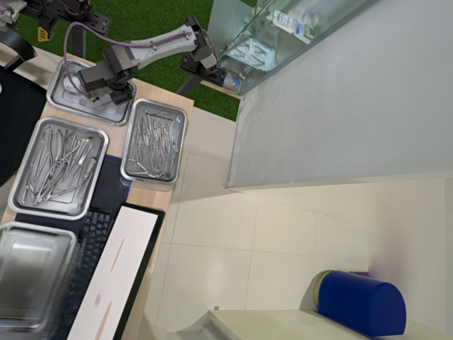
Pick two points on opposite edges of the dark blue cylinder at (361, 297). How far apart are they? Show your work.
True span ≈ 35.9 cm
Edges: (354, 328), (367, 277)
Span in the image = √((367 − 354)² + (328 − 277)²) = 53 px
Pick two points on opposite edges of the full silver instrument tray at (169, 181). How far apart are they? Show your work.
True span ≈ 32.0 cm
Edges: (147, 182), (163, 102)
Span in the image = √((163 − 147)² + (182 − 102)²) = 82 px
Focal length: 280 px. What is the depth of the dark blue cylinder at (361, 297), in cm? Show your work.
Distance from the camera = focal length × true span ÷ span in the image = 280 × 35.9 ÷ 53 = 189.7 cm
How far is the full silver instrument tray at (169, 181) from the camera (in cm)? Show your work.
Distance from the camera = focal length × true span ÷ span in the image = 280 × 32.0 ÷ 82 = 109.3 cm
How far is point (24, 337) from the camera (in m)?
0.846
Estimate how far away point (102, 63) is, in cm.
74.9
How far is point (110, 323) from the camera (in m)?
0.703
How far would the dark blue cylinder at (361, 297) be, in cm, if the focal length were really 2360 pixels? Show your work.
Distance from the camera = focal length × true span ÷ span in the image = 2360 × 35.9 ÷ 53 = 1598.6 cm
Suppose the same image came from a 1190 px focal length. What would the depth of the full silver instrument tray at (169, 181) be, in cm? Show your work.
Distance from the camera = focal length × true span ÷ span in the image = 1190 × 32.0 ÷ 82 = 464.4 cm
